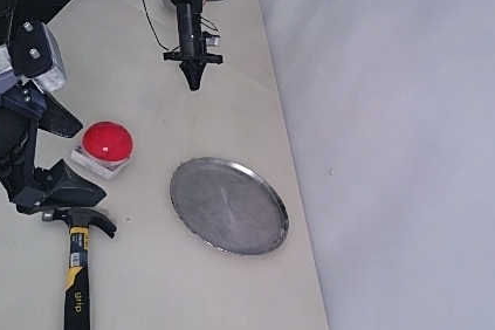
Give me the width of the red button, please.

0.095 m

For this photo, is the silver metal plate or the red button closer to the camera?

the red button

